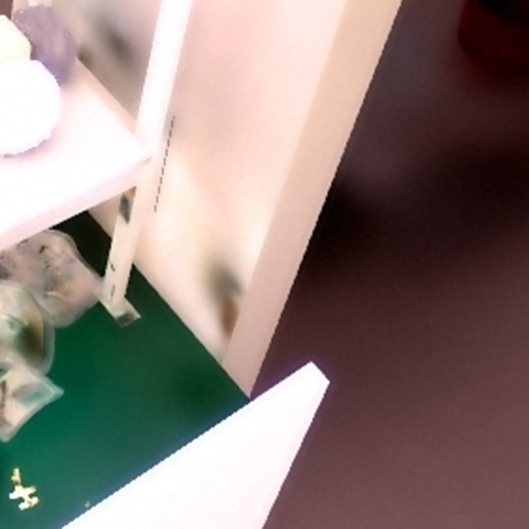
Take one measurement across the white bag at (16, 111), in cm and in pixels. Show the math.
Actual span ≈ 13.5 cm
Edge pixels: (14, 60), (19, 152)
Span in pixels = √((19 - 14)² + (152 - 60)²) = 92 px
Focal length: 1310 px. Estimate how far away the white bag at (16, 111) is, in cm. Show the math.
Distance from the camera = focal length × actual span / span in pixels = 1310 × 13.5 / 92 = 192.2 cm
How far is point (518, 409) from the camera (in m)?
3.23
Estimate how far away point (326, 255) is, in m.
3.46
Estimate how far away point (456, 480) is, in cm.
306.2
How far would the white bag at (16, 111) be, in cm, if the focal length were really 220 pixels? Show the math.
Distance from the camera = focal length × actual span / span in pixels = 220 × 13.5 / 92 = 32.3 cm
